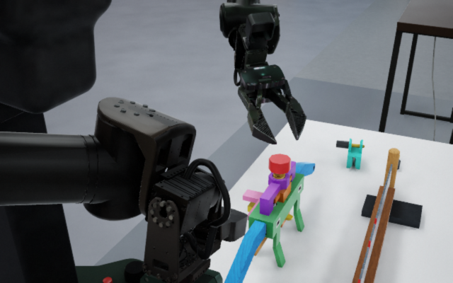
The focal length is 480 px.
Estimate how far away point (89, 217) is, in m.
2.259
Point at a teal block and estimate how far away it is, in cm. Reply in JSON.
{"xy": [351, 154], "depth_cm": 108.9}
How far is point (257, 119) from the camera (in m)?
0.867
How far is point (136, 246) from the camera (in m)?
2.072
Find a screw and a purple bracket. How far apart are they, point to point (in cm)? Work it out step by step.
Screw: pixel (282, 163), depth ≈ 78.1 cm
Purple bracket: pixel (283, 183), depth ≈ 79.9 cm
Difference in the image plane ≈ 3.4 cm
Depth difference = 79.9 - 78.1 = 1.8 cm
Distance = sqrt(difference in the image plane^2 + depth difference^2) = sqrt(3.4^2 + 1.8^2) = 3.8 cm
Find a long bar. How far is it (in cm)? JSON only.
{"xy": [376, 205], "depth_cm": 91.9}
